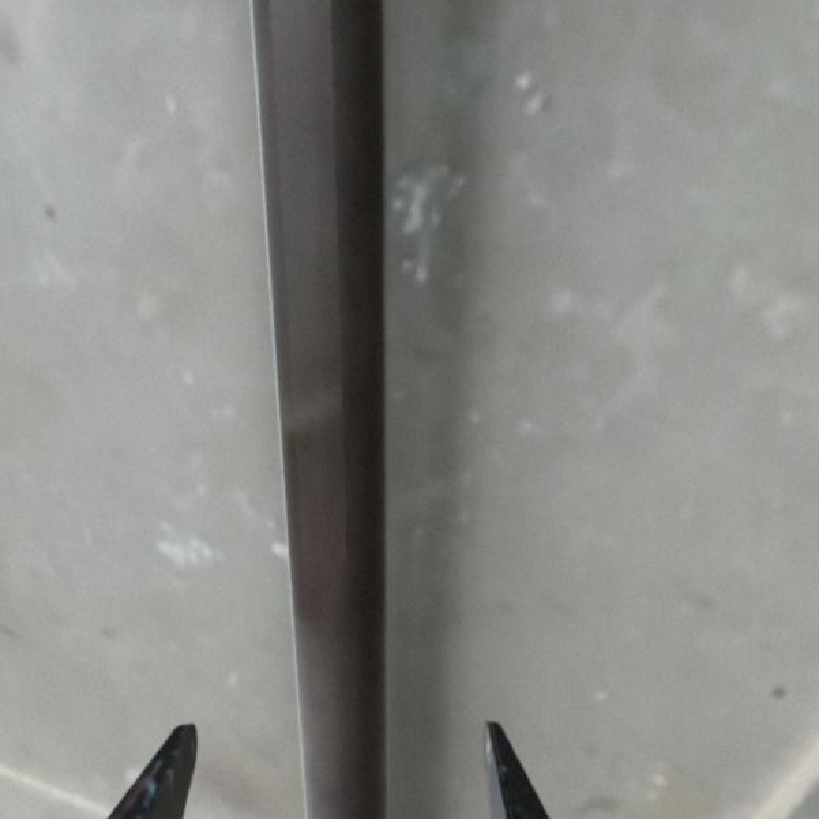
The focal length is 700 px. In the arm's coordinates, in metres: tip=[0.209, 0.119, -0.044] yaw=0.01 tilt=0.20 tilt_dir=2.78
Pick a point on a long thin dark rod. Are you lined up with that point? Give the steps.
Long thin dark rod: pixel (311, 146)
Spot straight below the gripper: (373, 629)
Offset right in the image ≈ -0.007 m
Offset up in the image ≈ 0.085 m
Image right, in the arm's axes = (cos(yaw), sin(yaw)) = (cos(0.01), sin(0.01)) = (1.000, 0.010)
Image up, in the arm's axes = (-sin(yaw), cos(yaw)) = (-0.010, 1.000)
Move = offset right * image right + offset up * image up = -0.007 * (1.000, 0.010) + 0.085 * (-0.010, 1.000) = (-0.008, 0.085) m
New position = tip + move = (0.209, 0.119) + (-0.008, 0.085) = (0.201, 0.204) m
Distance to move = sqrt((-0.008)^2 + 0.085^2) = 0.085 m
Lined up (within 0.02 m)? 0.085 >= 0.02, so no
